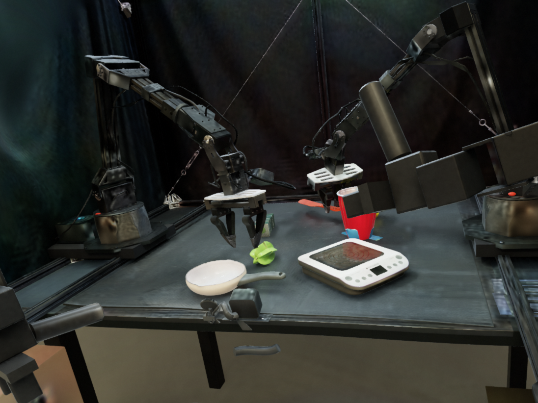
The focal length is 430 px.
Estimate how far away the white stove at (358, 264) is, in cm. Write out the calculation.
Actual size ~ 16.5 cm
Edge pixels: (317, 280), (396, 251)
Apparent size = sqrt((396 - 317)**2 + (280 - 251)**2) = 84 px
Distance = focal length * actual size / apparent size = 430 * 16.5 / 84 = 84.5 cm
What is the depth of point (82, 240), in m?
1.134
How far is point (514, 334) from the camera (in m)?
0.618
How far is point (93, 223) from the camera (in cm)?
113.2
